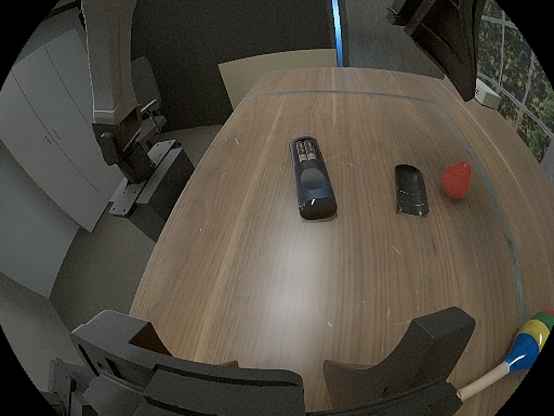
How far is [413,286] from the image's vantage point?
0.507 ft

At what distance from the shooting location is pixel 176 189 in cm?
36.8

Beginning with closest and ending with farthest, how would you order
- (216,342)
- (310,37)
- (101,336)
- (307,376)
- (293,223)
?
1. (101,336)
2. (307,376)
3. (216,342)
4. (293,223)
5. (310,37)

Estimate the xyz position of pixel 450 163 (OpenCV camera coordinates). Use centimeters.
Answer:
(26.1, -6.7, 22.9)

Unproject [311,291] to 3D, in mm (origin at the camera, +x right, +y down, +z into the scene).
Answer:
(31, 76, 175)

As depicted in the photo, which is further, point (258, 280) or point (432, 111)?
point (432, 111)

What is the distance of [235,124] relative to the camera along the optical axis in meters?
0.38

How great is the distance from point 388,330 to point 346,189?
16.2 centimetres

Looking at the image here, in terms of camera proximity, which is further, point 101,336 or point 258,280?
point 258,280

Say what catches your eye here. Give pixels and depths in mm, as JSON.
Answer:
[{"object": "power outlet box", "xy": [482, 94], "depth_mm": 302}, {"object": "remote control", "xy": [307, 177], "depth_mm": 232}, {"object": "battery cover", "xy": [409, 177], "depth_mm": 225}, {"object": "red strawberry", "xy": [456, 181], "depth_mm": 175}]

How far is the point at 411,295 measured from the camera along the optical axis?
151 mm

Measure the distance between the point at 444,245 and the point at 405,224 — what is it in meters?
0.05

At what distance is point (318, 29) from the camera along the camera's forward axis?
3.807ft

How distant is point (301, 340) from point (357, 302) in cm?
5.9

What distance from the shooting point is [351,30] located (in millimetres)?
1136

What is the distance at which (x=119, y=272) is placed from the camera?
4.101ft

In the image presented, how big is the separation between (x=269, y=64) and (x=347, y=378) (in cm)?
191.9

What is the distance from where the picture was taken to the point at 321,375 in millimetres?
128
